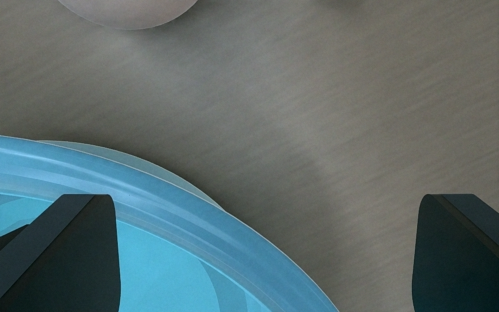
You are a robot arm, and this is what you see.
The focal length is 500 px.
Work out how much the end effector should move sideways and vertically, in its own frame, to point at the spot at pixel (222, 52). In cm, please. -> 1.4 centimetres left / 2.4 centimetres up
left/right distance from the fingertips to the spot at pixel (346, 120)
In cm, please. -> 3.8 centimetres right
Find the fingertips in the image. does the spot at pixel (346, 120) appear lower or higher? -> higher
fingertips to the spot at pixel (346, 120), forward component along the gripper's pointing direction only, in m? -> 0.134 metres
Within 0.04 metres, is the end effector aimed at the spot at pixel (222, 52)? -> yes
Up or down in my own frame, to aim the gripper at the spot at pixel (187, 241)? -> down
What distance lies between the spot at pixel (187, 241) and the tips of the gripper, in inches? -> 2.0 inches
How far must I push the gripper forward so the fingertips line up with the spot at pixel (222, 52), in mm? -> 130 millimetres
